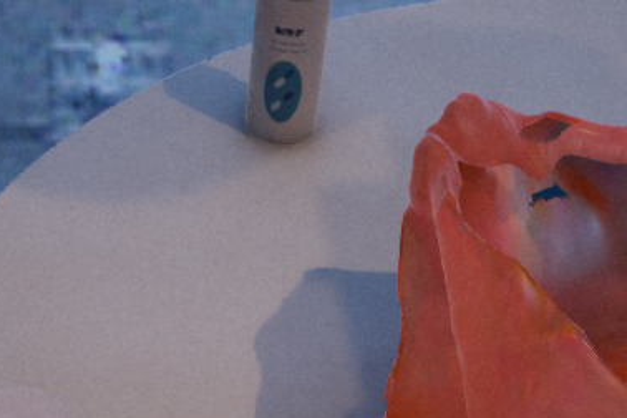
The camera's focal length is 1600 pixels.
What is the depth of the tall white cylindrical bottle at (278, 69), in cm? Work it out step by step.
Actual size ≈ 4.1 cm
Opposite edges: (250, 67), (323, 74)
Size in pixels = √((323 - 250)² + (74 - 67)²) = 73 px
Distance from the camera = focal length · actual size / size in pixels = 1600 · 4.1 / 73 = 89.9 cm
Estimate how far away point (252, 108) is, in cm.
91.2
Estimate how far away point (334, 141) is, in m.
0.924
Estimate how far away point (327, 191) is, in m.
0.888
